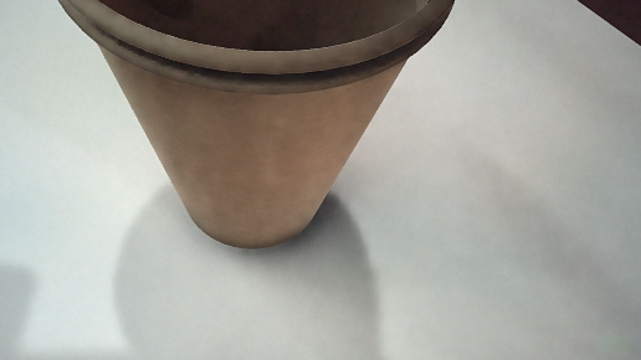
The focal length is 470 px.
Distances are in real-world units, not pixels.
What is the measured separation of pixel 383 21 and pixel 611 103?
0.512 ft

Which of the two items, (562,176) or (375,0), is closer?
(375,0)

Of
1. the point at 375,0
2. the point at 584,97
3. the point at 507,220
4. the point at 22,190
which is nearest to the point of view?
the point at 375,0

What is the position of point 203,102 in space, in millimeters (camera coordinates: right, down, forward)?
(-21, -14, 81)

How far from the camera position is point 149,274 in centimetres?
15.4

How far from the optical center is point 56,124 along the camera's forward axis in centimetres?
17.8

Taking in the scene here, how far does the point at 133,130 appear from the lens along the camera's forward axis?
182 mm

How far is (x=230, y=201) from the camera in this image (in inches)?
4.84

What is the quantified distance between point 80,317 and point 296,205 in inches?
3.07

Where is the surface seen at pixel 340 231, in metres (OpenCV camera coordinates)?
(0.007, 0.019, 0.172)

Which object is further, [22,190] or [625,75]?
[625,75]

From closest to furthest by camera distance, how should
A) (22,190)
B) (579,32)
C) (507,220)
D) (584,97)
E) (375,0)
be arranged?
(375,0) → (22,190) → (507,220) → (584,97) → (579,32)

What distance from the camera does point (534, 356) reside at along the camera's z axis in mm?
159

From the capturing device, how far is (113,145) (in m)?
0.177

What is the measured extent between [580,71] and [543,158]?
0.208ft

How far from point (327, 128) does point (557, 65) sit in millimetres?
187

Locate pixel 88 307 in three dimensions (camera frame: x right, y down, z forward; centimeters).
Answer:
(-7.4, 4.0, 14.5)

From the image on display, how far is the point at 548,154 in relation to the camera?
0.205 m

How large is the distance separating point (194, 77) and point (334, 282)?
106mm

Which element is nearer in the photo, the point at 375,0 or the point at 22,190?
the point at 375,0

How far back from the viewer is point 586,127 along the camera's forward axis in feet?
0.709

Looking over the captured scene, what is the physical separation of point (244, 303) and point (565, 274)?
11.6 cm

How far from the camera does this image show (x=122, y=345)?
0.141m
